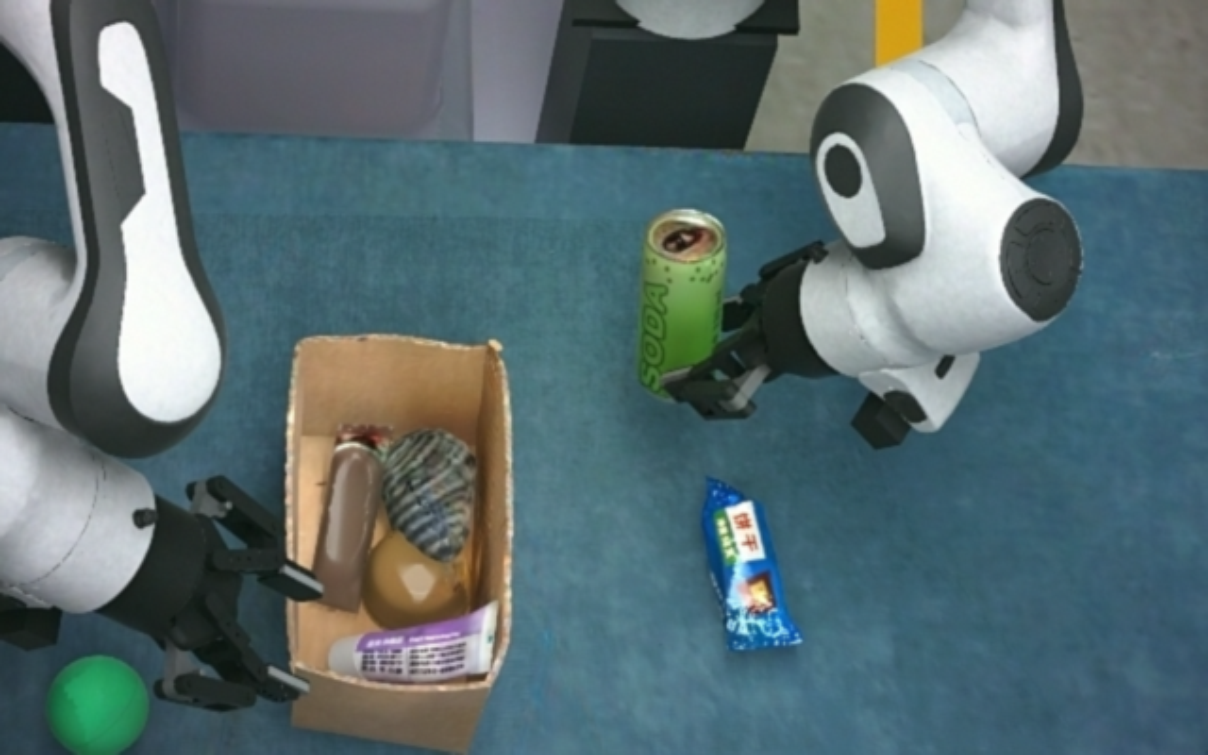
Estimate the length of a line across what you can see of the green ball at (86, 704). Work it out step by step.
Physical size ≈ 6.5 cm
Opposite edges: (47, 704), (149, 704)
Apparent size = 149 − 47 = 102 px
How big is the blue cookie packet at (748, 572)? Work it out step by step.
Physical size ≈ 11.9 cm
Opposite edges: (729, 485), (766, 647)
Apparent size = √((766 − 729)² + (647 − 485)²) = 166 px
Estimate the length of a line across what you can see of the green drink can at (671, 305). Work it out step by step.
Physical size ≈ 5.4 cm
Opposite edges: (639, 304), (722, 309)
Apparent size = √((722 − 639)² + (309 − 304)²) = 83 px
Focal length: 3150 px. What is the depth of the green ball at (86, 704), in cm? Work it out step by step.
Depth = focal length × physical size / apparent size = 3150 × 6.5 / 102 = 200.7 cm
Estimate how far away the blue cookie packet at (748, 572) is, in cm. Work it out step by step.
Depth = focal length × physical size / apparent size = 3150 × 11.9 / 166 = 225.8 cm
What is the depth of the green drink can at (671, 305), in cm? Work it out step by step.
Depth = focal length × physical size / apparent size = 3150 × 5.4 / 83 = 204.9 cm
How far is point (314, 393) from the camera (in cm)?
210.6
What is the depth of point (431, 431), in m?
2.125
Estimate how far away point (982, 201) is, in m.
1.809
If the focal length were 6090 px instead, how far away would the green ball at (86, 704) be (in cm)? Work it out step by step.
Depth = focal length × physical size / apparent size = 6090 × 6.5 / 102 = 388.1 cm
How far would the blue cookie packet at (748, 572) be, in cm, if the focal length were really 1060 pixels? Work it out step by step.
Depth = focal length × physical size / apparent size = 1060 × 11.9 / 166 = 76.0 cm
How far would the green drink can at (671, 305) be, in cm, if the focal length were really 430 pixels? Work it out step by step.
Depth = focal length × physical size / apparent size = 430 × 5.4 / 83 = 28.0 cm
